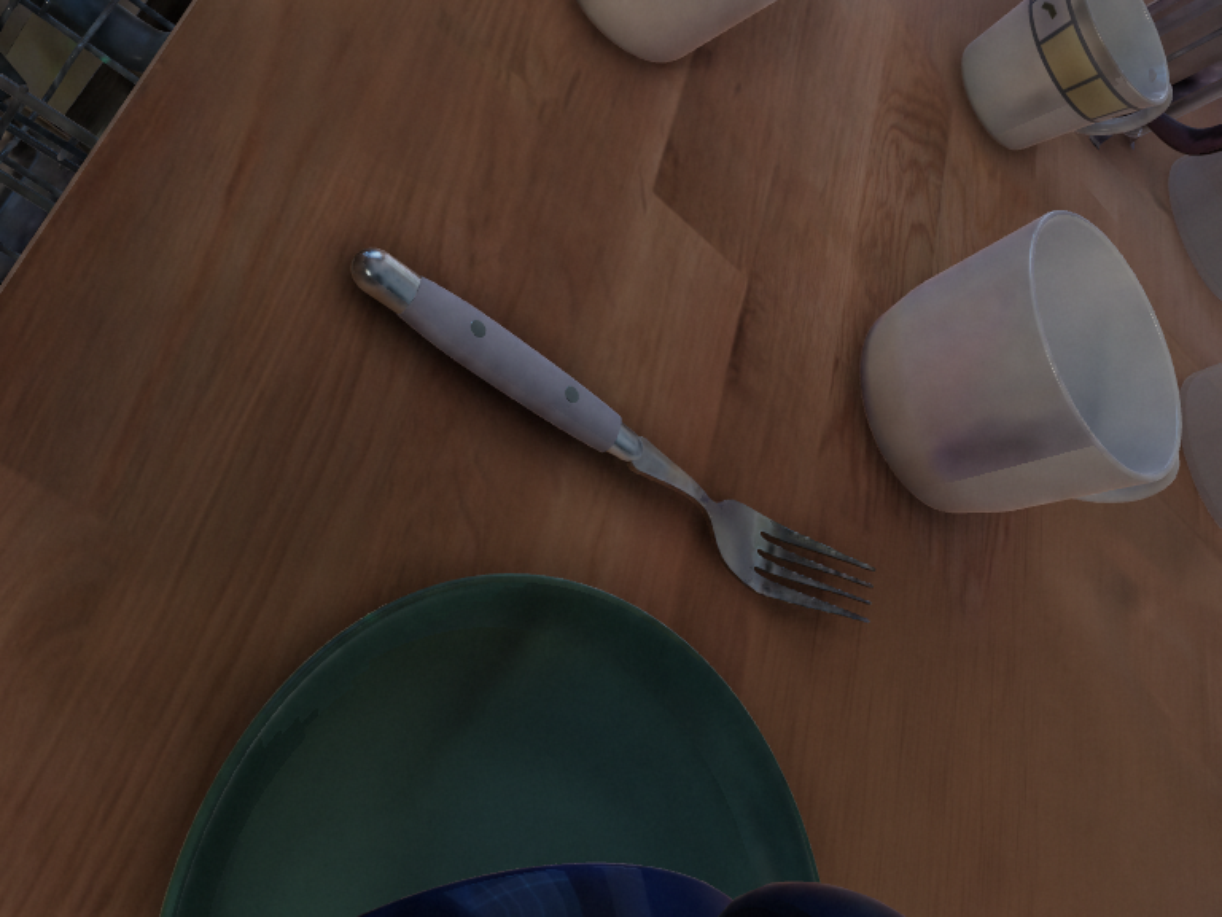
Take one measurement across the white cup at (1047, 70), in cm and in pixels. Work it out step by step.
Real span ≈ 10.3 cm
Opposite edges: (963, 84), (1164, 52)
Apparent span = √((1164 - 963)² + (84 - 52)²) = 204 px
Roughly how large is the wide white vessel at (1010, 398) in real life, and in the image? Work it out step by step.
Real span ≈ 12.4 cm
Opposite edges: (886, 461), (1159, 324)
Apparent span = √((1159 - 886)² + (461 - 324)²) = 305 px
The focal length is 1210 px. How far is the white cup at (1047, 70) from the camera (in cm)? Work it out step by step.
Depth = focal length × real span / apparent span = 1210 × 10.3 / 204 = 61.1 cm
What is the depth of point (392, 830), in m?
0.278
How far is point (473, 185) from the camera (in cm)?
36.2
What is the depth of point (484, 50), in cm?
38.3
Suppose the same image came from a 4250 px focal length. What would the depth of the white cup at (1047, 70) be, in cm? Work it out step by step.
Depth = focal length × real span / apparent span = 4250 × 10.3 / 204 = 214.6 cm
